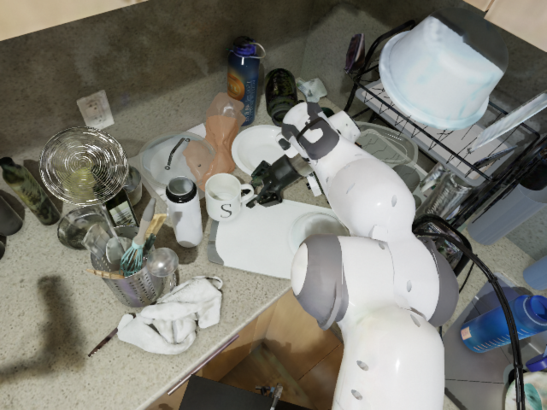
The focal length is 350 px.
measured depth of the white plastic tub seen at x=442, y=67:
68.4 centimeters
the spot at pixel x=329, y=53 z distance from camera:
120.6 centimeters
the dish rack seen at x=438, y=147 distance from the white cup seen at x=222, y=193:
58.2 centimeters
